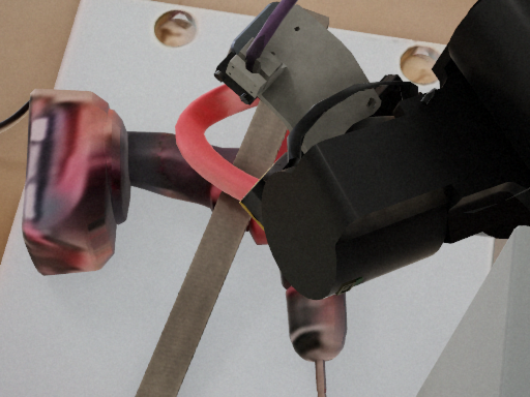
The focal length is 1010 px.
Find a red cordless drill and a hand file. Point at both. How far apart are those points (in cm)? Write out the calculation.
Red cordless drill: pixel (66, 228), depth ≈ 66.8 cm
Hand file: pixel (233, 215), depth ≈ 70.6 cm
Gap in the image plane ≈ 10.9 cm
Depth gap = 70.6 − 66.8 = 3.8 cm
Straight-line distance = √(gap in the image plane² + depth gap²) = √(10.9² + 3.8²) = 11.5 cm
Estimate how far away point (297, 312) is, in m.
0.680
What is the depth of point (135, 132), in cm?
73.9
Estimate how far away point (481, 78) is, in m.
0.403
